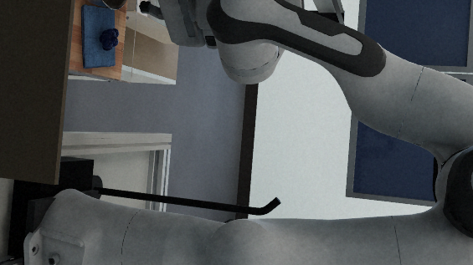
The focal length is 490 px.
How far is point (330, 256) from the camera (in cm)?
62.9
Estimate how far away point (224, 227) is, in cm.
62.5
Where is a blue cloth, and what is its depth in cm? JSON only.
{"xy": [95, 20], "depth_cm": 86.2}
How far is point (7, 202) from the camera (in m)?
0.766
